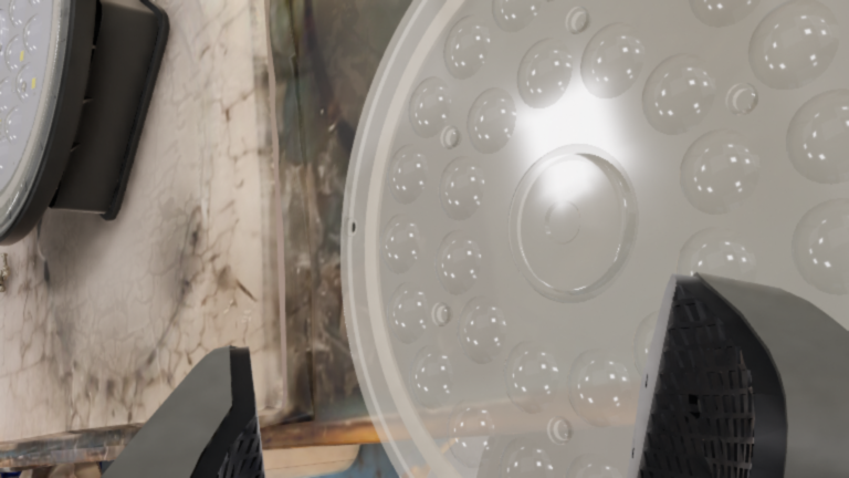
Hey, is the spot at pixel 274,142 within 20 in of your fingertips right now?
Yes
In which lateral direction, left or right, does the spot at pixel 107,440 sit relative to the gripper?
left
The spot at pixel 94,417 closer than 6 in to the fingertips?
No
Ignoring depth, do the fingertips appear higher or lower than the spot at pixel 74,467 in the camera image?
Higher
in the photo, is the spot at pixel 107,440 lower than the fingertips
Yes
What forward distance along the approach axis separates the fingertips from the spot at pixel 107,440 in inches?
8.5
